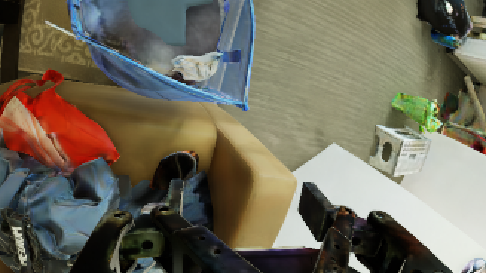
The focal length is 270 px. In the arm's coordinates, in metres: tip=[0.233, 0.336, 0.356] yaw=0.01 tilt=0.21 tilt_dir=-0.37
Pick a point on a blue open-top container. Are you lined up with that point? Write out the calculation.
Blue open-top container: at (237, 8)
Spot straight below the gripper: (183, 97)
Offset right in the picture ≈ 0.109 m
Offset up in the picture ≈ 0.174 m
Picture right, in the arm's axes = (cos(yaw), sin(yaw)) = (cos(0.01), sin(0.01)) = (1.000, 0.010)
Picture up, in the arm's axes = (-sin(yaw), cos(yaw)) = (-0.010, 1.000)
Move = offset right × picture right + offset up × picture up = 0.109 × (1.000, 0.010) + 0.174 × (-0.010, 1.000) = (0.107, 0.175) m
Goal = tip + move = (0.233, 0.336) + (0.107, 0.175) = (0.340, 0.511) m
Length of the move = √(0.107² + 0.175²) = 0.205 m
Lined up (within 0.02 m)? 0.205 ≥ 0.02, so no
